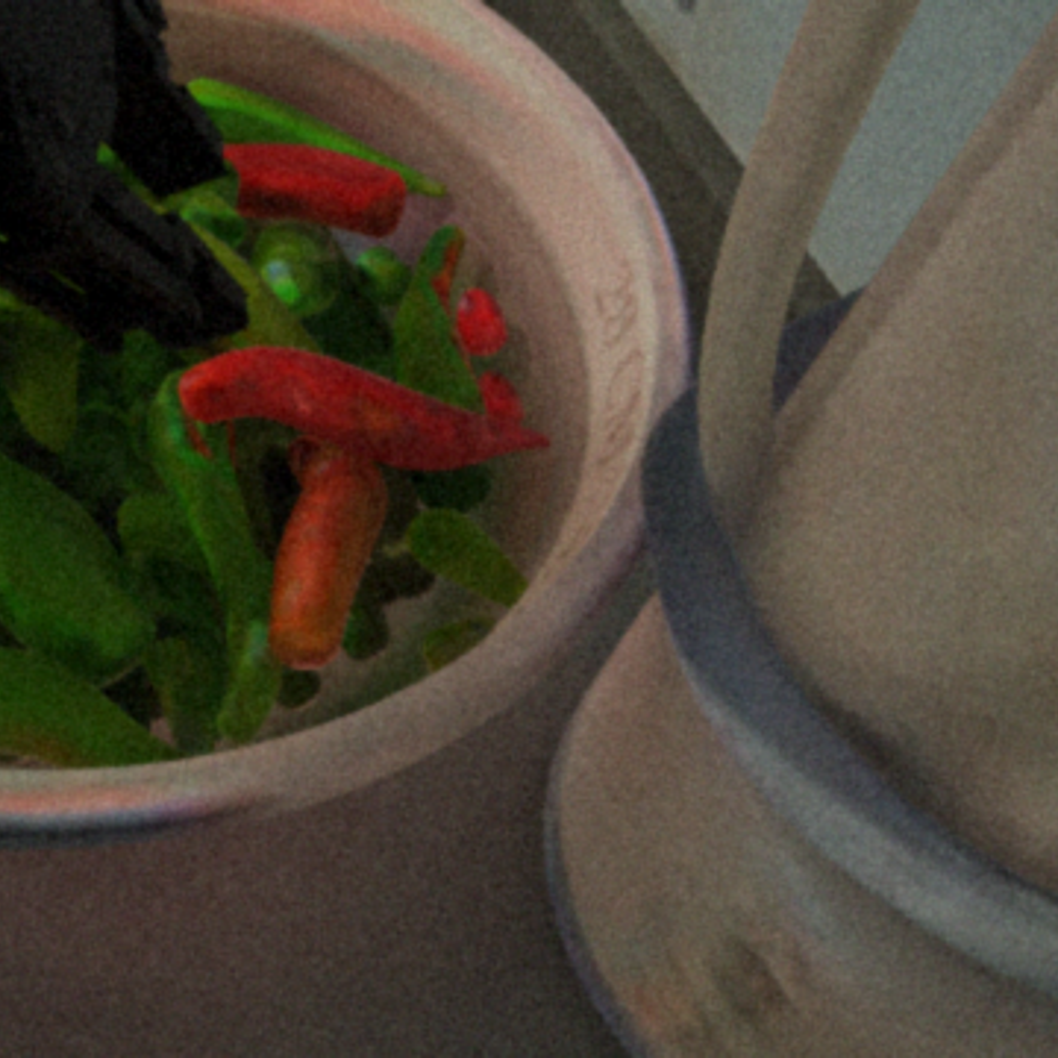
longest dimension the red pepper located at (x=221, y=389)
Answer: Somewhere around 5.6 centimetres.
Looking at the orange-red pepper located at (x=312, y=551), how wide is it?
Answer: The orange-red pepper located at (x=312, y=551): about 1.6 centimetres.
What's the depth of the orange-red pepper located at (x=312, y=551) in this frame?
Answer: About 27.1 centimetres.
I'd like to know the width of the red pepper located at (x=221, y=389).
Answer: I'd say 1.7 centimetres.
